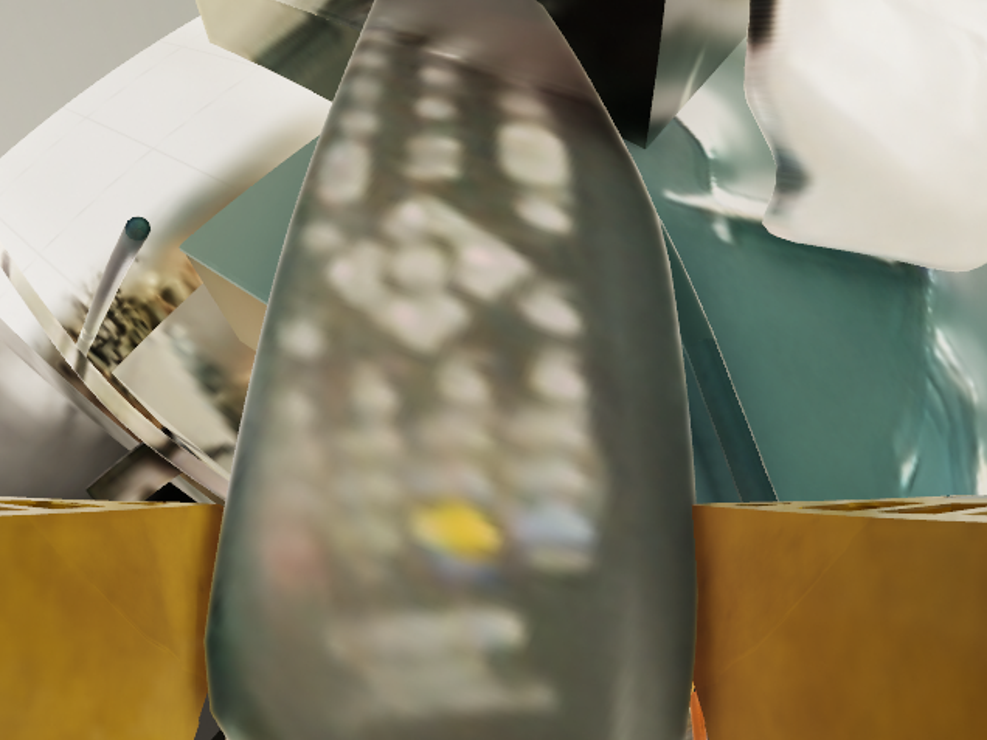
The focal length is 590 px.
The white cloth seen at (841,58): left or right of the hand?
right

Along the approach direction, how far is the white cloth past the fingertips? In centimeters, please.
about 5.3 cm

